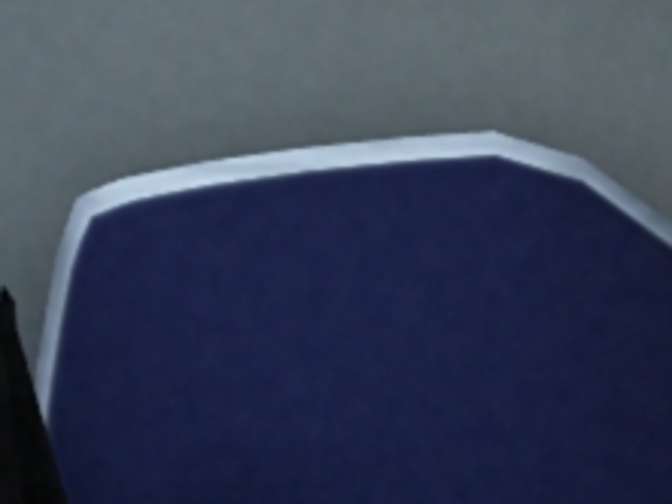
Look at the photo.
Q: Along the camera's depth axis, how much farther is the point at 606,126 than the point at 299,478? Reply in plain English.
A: The depth of the point at 606,126 minus the depth of the point at 299,478 comes out to 4.6cm.
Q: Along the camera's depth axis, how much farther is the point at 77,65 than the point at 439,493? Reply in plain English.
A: The depth of the point at 77,65 minus the depth of the point at 439,493 comes out to 5.4cm.
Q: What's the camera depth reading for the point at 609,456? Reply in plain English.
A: The point at 609,456 sits 11.3cm from the camera.
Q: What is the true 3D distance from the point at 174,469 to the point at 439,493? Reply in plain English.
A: In the real scene, the point at 174,469 and the point at 439,493 are separated by 1.6cm, point to point.
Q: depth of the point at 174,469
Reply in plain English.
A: The range from the camera to the point at 174,469 is 11.8cm.
